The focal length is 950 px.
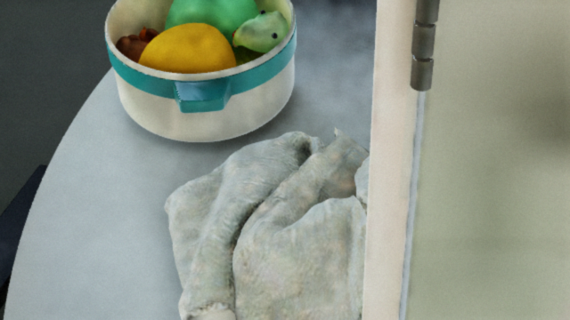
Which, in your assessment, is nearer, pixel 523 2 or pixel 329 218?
pixel 523 2

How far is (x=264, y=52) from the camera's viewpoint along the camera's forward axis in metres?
0.599

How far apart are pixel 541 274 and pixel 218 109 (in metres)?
0.368

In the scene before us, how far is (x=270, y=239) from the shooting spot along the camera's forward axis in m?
0.463

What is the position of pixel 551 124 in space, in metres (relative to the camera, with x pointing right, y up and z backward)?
(0.051, 0.007, -0.182)

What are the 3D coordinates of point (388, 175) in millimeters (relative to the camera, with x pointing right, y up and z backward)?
(22, -3, -203)

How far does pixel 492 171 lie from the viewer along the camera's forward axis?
0.194 meters

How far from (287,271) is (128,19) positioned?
10.26 inches

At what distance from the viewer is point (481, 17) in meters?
0.171

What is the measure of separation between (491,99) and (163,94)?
1.359ft

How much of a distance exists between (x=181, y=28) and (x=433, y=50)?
1.408ft

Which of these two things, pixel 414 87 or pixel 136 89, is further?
pixel 136 89

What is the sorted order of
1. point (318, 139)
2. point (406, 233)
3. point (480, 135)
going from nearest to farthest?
point (480, 135), point (406, 233), point (318, 139)

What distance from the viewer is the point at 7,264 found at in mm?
1401

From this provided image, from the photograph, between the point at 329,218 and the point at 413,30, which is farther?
the point at 329,218

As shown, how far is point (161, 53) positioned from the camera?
1.901ft

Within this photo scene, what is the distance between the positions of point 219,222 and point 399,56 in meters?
0.312

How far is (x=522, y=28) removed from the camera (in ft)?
0.559

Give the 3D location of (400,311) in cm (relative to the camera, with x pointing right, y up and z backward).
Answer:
(2.8, -3.7, -23.4)

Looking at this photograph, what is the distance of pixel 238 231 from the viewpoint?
0.486 metres

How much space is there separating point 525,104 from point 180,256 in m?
0.357

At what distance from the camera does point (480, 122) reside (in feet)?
0.611

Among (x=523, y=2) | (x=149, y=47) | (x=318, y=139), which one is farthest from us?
(x=149, y=47)
